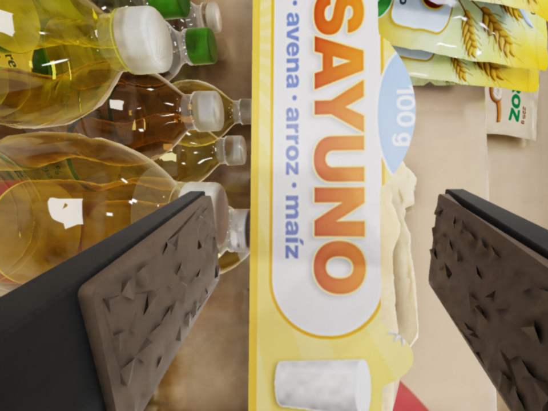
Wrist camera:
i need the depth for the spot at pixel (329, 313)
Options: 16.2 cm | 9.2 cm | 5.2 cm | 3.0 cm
9.2 cm
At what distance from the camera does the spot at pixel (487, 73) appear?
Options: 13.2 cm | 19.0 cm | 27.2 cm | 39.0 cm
19.0 cm
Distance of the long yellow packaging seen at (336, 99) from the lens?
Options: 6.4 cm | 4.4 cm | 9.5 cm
9.5 cm
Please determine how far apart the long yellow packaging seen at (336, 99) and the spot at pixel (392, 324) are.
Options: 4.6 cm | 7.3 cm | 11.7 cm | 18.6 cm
11.7 cm
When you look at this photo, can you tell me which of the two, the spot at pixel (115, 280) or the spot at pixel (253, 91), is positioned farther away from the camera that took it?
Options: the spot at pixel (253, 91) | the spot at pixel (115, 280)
the spot at pixel (253, 91)
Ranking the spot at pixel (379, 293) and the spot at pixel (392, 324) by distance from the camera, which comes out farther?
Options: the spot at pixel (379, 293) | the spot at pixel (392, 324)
the spot at pixel (392, 324)
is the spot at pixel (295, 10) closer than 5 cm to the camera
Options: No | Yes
No
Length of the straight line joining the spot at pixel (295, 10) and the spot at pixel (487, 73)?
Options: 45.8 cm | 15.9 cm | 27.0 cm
15.9 cm
